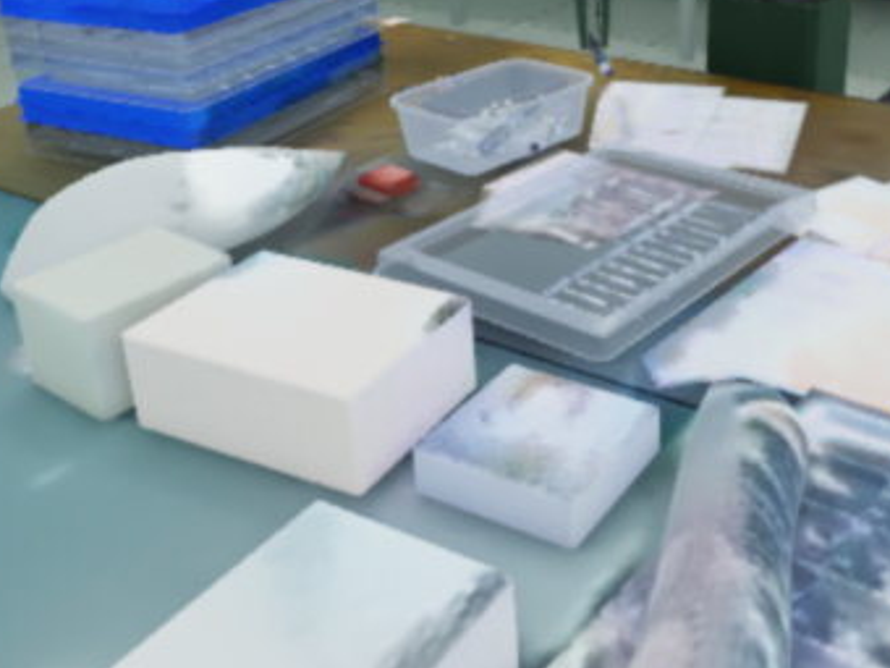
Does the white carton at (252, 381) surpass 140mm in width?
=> Yes
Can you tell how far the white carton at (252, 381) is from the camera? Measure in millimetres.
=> 668mm
